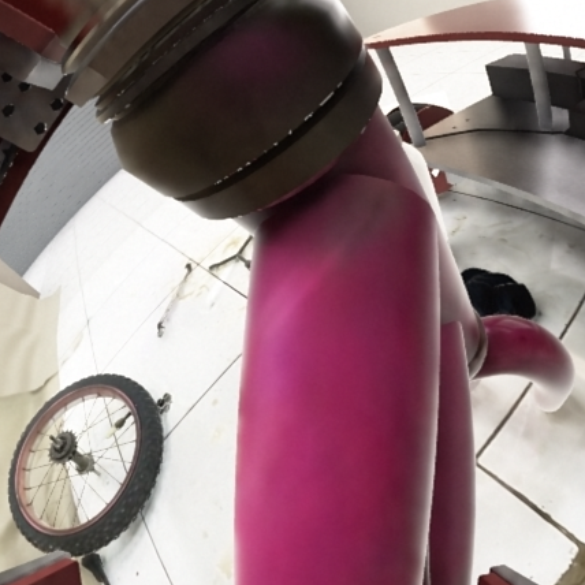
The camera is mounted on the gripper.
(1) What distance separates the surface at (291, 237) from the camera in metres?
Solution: 0.05 m
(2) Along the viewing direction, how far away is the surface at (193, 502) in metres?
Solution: 0.46 m
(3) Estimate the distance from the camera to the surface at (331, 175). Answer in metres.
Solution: 0.05 m
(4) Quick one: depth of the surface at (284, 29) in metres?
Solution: 0.04 m
